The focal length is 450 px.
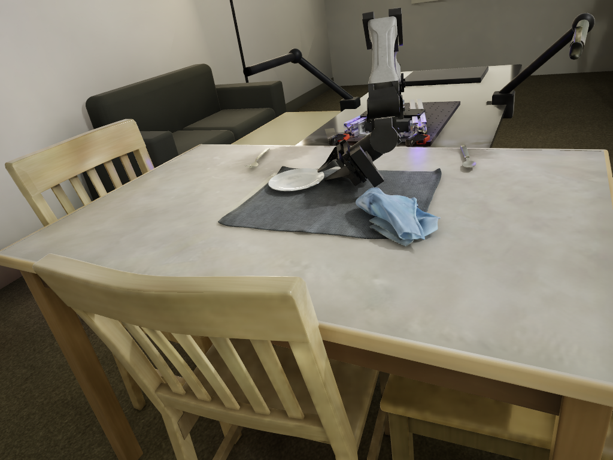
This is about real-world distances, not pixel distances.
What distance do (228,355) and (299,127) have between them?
7.530 ft

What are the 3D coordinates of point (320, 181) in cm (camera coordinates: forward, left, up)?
(108.8, -3.4, 11.7)

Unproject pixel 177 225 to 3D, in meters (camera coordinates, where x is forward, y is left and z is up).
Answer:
(1.022, 0.291, 0.010)

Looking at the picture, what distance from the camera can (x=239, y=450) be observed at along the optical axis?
1.362m

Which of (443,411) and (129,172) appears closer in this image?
(443,411)

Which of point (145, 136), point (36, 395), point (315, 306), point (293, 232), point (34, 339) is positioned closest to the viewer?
point (315, 306)

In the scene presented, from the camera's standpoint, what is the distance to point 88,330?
2.004 meters

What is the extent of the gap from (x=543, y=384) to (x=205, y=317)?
0.412 metres

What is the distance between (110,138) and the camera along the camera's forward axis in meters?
1.430

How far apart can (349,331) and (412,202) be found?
13.66 inches

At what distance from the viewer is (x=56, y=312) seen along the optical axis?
1.097 meters

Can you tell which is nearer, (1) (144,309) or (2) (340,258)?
(1) (144,309)

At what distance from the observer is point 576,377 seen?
50.8cm

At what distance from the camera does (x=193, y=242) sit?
935 millimetres

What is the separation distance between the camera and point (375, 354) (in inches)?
26.58

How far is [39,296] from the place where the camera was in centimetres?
107.7

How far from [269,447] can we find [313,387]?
2.704ft
